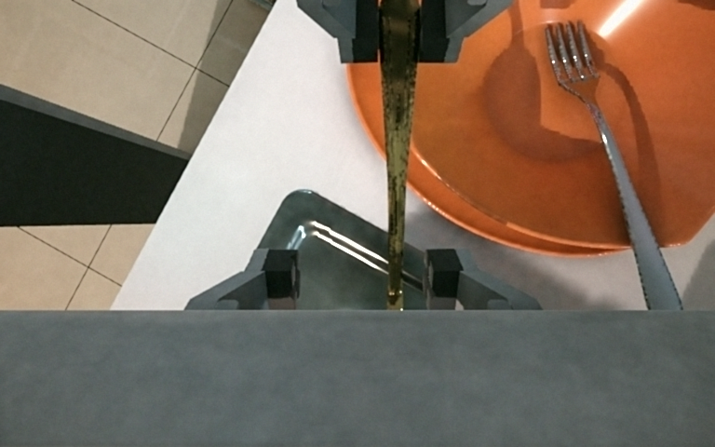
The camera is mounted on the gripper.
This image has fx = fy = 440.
Prompt: What lateral correction lines the TCP up with the surface at column 189, row 215?
[a] left 119 millimeters
[b] right 119 millimeters
Response: a

Prompt: Quick check: fingertips to the metal spoon at column 399, row 97, along the approach axis, how far?
[a] 15 millimeters
[b] 7 millimeters
[c] 31 millimeters
Response: c

Prompt: From where the fingers are now, what move reaches the metal fork at column 654, row 285? Give all three directions.
[a] right 148 millimeters / down 42 millimeters / forward 51 millimeters
[b] left 148 millimeters / up 42 millimeters / forward 51 millimeters
[c] right 148 millimeters / up 42 millimeters / forward 51 millimeters
[d] left 148 millimeters / down 42 millimeters / forward 51 millimeters
Response: a

Prompt: Tell the distance of the fingers tips to the surface at column 649, row 267.
[a] 271 millimeters
[b] 161 millimeters
Response: b

Prompt: Shift the hand to face the metal spoon at column 399, row 97: how much over and up or down?
[a] right 14 millimeters / down 53 millimeters
[b] right 14 millimeters / up 53 millimeters
Response: b

